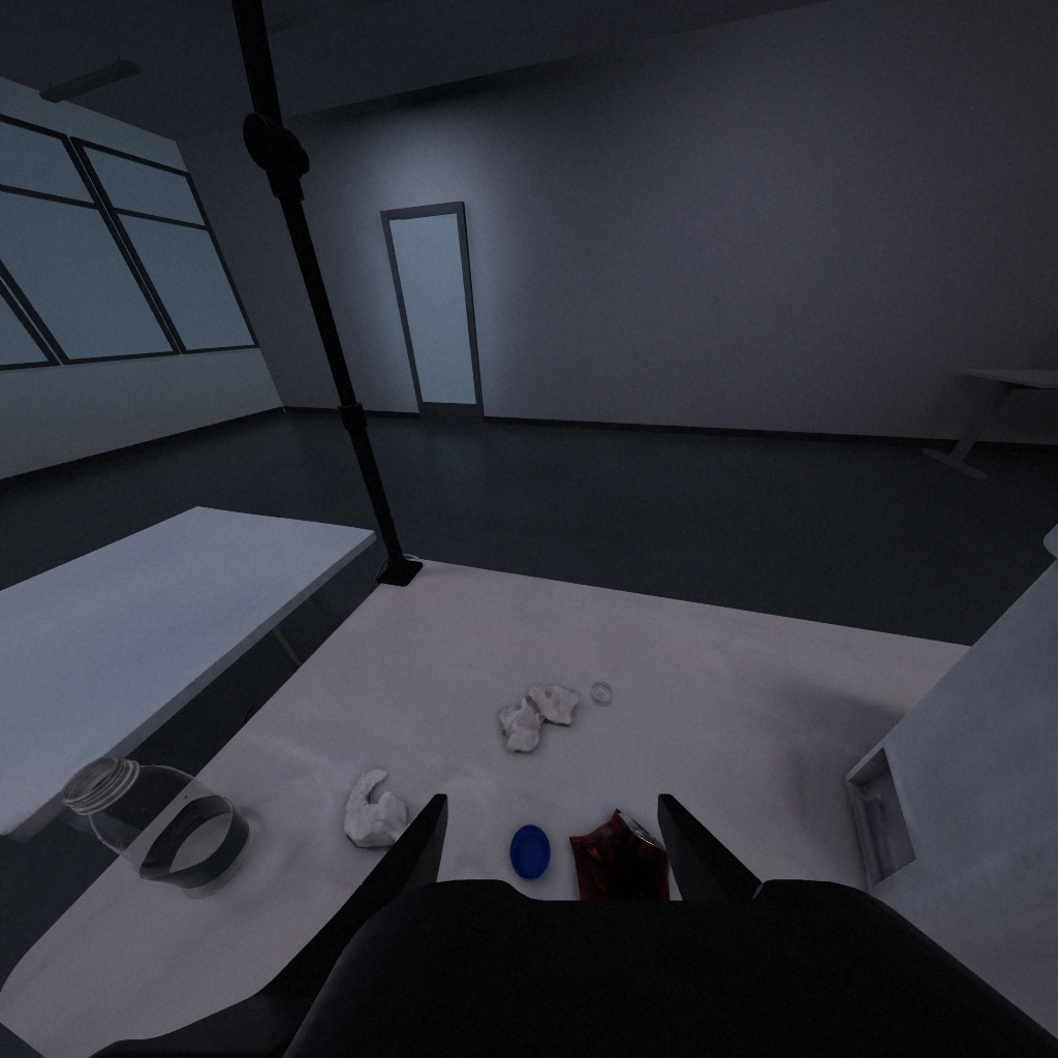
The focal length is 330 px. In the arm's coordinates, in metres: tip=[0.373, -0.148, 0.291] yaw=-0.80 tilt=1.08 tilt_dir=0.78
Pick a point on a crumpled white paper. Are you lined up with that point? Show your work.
Crumpled white paper: at (534, 712)
Going straight down, the gripper lands at: (546, 947)
Error right in the image ≈ -0.007 m
Error up in the image ≈ 0.195 m
Image right, in the arm's axes = (cos(yaw), sin(yaw)) = (cos(-0.80), sin(-0.80)) = (0.697, -0.717)
Image up, in the arm's axes = (-sin(yaw), cos(yaw)) = (0.717, 0.697)
Move = error right * image right + error up * image up = -0.007 * (0.697, -0.717) + 0.195 * (0.717, 0.697) = (0.135, 0.141) m
Goal = tip + move = (0.373, -0.148) + (0.135, 0.141) = (0.508, -0.007) m
Length of the move = sqrt(0.135^2 + 0.141^2) = 0.195 m
Lined up (within 0.02 m)? 0.195 >= 0.02, so no
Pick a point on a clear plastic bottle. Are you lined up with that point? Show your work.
Clear plastic bottle: at (129, 810)
Going straight down, the gripper lands at: (546, 947)
Error right in the image ≈ -0.305 m
Error up in the image ≈ 0.049 m
Image right, in the arm's axes = (cos(yaw), sin(yaw)) = (cos(-0.80), sin(-0.80)) = (0.697, -0.717)
Image up, in the arm's axes = (-sin(yaw), cos(yaw)) = (0.717, 0.697)
Move = error right * image right + error up * image up = -0.305 * (0.697, -0.717) + 0.049 * (0.717, 0.697) = (-0.177, 0.253) m
Goal = tip + move = (0.373, -0.148) + (-0.177, 0.253) = (0.196, 0.105) m
Length of the move = sqrt((-0.177)^2 + 0.253^2) = 0.309 m
Lined up (within 0.02 m)? 0.309 >= 0.02, so no
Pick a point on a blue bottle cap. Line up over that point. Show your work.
Blue bottle cap: at (532, 841)
Going straight down, the gripper lands at: (546, 947)
Error right in the image ≈ -0.011 m
Error up in the image ≈ 0.068 m
Image right, in the arm's axes = (cos(yaw), sin(yaw)) = (cos(-0.80), sin(-0.80)) = (0.697, -0.717)
Image up, in the arm's axes = (-sin(yaw), cos(yaw)) = (0.717, 0.697)
Move = error right * image right + error up * image up = -0.011 * (0.697, -0.717) + 0.068 * (0.717, 0.697) = (0.041, 0.055) m
Goal = tip + move = (0.373, -0.148) + (0.041, 0.055) = (0.414, -0.093) m
Length of the move = sqrt(0.041^2 + 0.055^2) = 0.069 m
Lined up before moving (within 0.02 m)? 0.069 >= 0.02, so no
